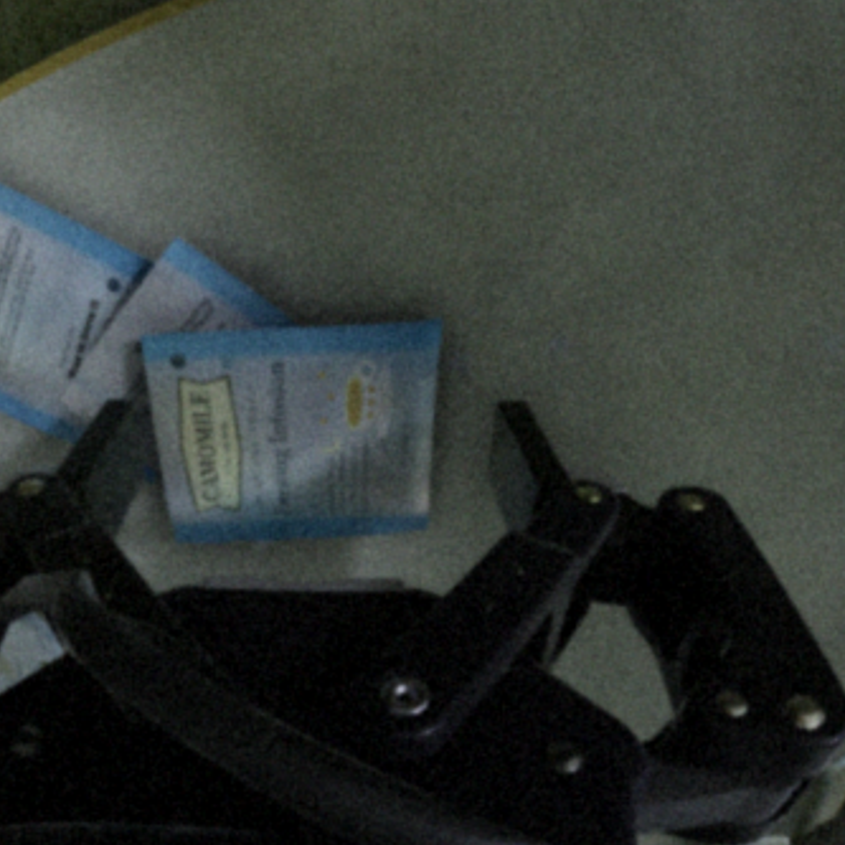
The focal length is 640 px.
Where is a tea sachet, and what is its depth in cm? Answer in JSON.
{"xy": [272, 465], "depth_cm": 16.9}
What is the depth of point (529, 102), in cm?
14.2
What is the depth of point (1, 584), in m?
0.103
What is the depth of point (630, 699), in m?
0.212
